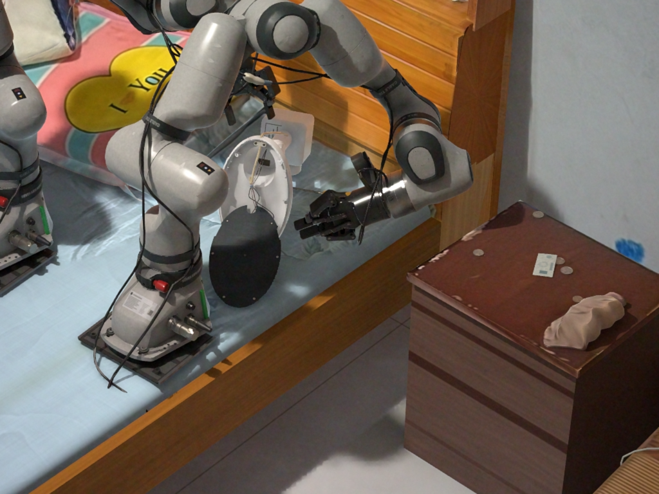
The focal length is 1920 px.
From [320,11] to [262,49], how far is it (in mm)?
140

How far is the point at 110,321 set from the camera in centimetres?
365.5

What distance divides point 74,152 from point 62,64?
0.237 m

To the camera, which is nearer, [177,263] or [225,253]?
[177,263]

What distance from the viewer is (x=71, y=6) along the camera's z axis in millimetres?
4280

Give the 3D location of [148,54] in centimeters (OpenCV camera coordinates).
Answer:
(-39.5, -42.0, 419.0)

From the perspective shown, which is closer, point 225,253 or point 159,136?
point 159,136

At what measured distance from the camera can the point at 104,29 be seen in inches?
167.99

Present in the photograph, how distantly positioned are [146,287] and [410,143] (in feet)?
1.866

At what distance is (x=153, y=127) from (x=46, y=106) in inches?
28.72

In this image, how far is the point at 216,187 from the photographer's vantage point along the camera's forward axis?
341.6cm

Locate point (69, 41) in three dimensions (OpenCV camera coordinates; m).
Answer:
(-0.567, -0.449, 4.182)

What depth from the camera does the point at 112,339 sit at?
3615mm

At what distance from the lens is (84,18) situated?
14.071 ft

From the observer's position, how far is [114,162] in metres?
3.491

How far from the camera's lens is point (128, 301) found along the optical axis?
11.793 ft

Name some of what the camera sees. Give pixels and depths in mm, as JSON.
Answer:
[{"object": "paper money note", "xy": [549, 260], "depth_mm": 3708}, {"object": "crumpled cloth", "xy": [587, 318], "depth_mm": 3496}, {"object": "dark grey cover plate", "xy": [246, 265], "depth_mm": 3804}]
